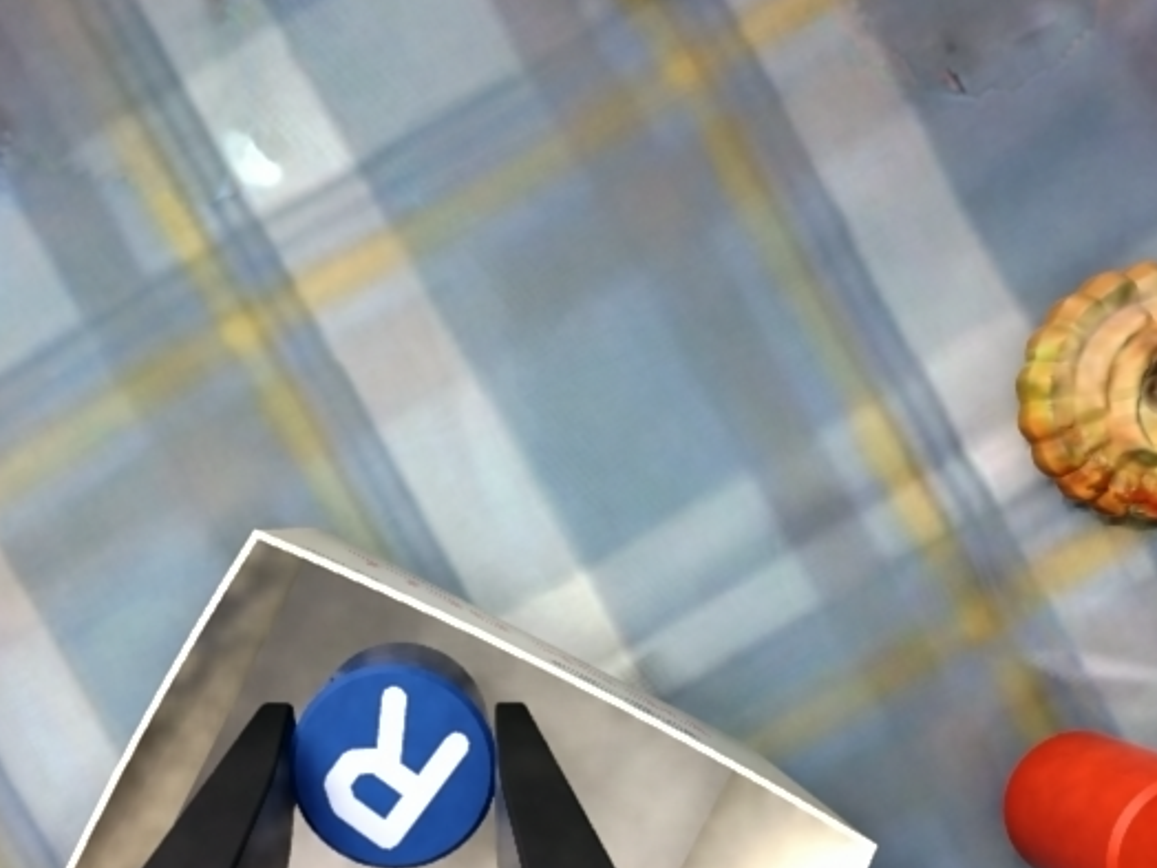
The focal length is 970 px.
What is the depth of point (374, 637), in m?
0.173
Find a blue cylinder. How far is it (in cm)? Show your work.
Position in the image: (407, 716)
Edges: (289, 756), (494, 756)
Span in the image = 494 - 289 = 205 px
Actual span ~ 2.7 cm
Depth = focal length * actual span / span in the image = 970 * 2.7 / 205 = 12.8 cm
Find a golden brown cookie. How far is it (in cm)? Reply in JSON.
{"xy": [1122, 374], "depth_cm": 16.4}
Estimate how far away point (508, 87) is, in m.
0.171
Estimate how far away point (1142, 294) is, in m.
0.167
